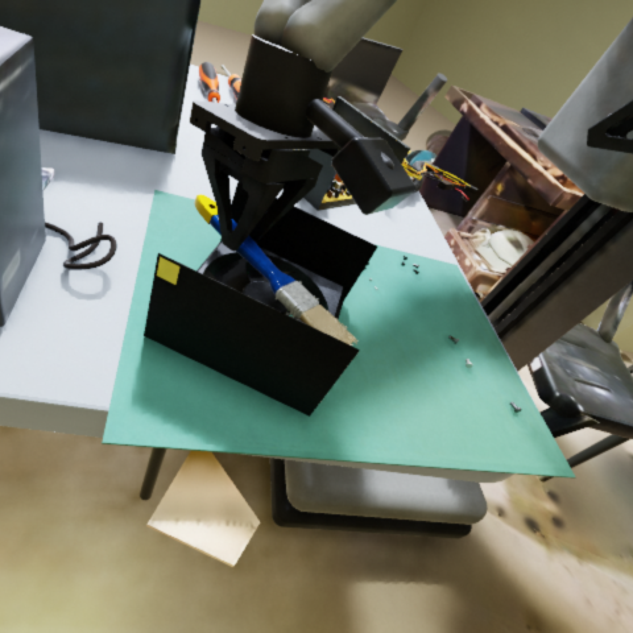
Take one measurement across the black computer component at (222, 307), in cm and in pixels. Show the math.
Physical size ~ 13.9 cm
Endpoints: (154, 274), (346, 367)
Size in the image = sqrt((346 - 154)**2 + (367 - 274)**2) = 213 px
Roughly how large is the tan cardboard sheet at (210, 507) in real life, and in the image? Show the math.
Physical size ~ 6.7 cm
Endpoints: (170, 484), (253, 533)
Size in the image = sqrt((253 - 170)**2 + (533 - 484)**2) = 96 px
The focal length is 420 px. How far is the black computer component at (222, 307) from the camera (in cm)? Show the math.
Depth = focal length * physical size / size in the image = 420 * 13.9 / 213 = 27.4 cm
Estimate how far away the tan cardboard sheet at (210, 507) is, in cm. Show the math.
Depth = focal length * physical size / size in the image = 420 * 6.7 / 96 = 29.3 cm
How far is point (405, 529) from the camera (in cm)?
92.8
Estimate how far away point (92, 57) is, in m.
0.42
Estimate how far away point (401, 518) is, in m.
0.89
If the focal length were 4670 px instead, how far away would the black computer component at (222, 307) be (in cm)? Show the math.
Depth = focal length * physical size / size in the image = 4670 * 13.9 / 213 = 304.8 cm
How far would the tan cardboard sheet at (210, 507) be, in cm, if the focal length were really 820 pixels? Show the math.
Depth = focal length * physical size / size in the image = 820 * 6.7 / 96 = 57.2 cm
